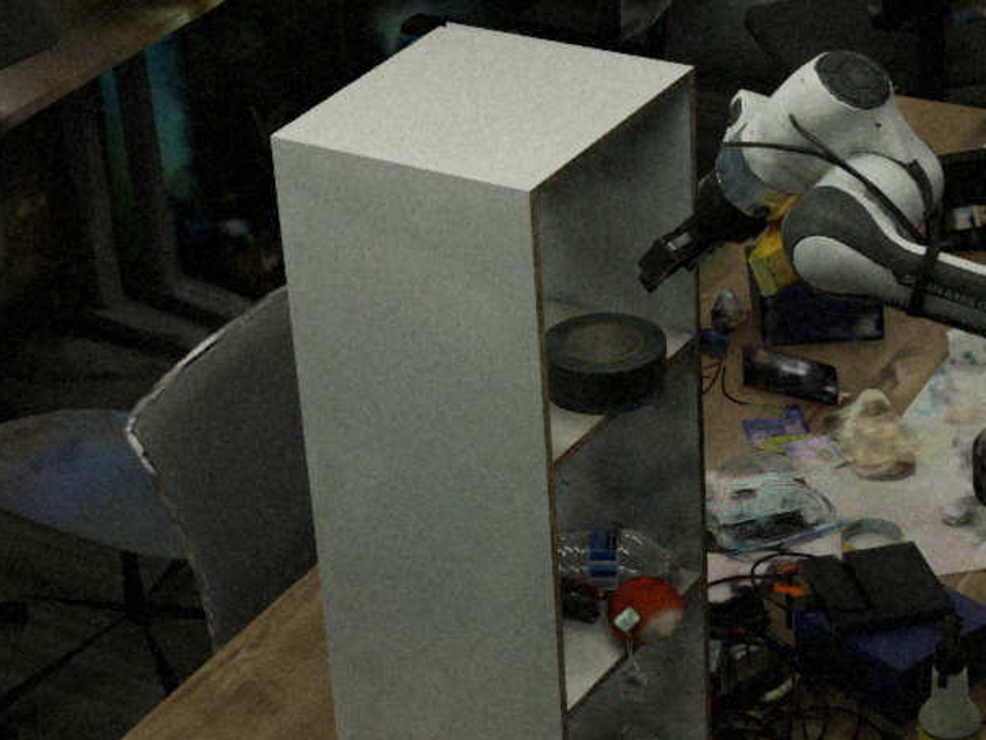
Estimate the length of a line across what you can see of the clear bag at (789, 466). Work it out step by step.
Real size ≈ 13.1 cm
Opposite edges: (738, 459), (831, 472)
Size in the image = √((831 − 738)² + (472 − 459)²) = 94 px
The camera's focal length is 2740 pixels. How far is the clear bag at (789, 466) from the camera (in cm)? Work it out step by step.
Distance from the camera = focal length × real size ÷ size in the image = 2740 × 13.1 ÷ 94 = 381.9 cm
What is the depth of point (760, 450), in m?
3.835
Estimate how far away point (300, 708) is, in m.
3.401
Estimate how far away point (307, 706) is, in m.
3.403
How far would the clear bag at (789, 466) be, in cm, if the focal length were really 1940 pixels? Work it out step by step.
Distance from the camera = focal length × real size ÷ size in the image = 1940 × 13.1 ÷ 94 = 270.4 cm
